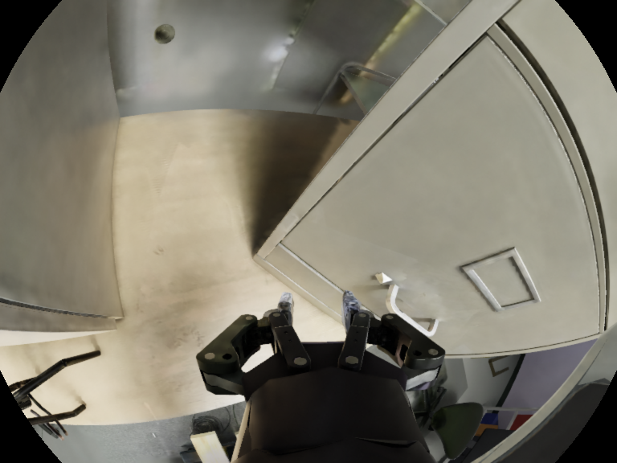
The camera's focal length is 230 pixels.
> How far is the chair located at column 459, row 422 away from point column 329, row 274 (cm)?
Approx. 166.3 centimetres
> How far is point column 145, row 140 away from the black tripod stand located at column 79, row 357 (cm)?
Approx. 44.0 centimetres
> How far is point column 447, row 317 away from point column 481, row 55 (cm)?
Approx. 27.2 centimetres
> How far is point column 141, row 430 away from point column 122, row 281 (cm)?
Approx. 118.8 centimetres
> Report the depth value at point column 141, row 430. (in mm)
Approx. 679 millimetres
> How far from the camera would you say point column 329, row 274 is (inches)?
Approx. 12.2 inches
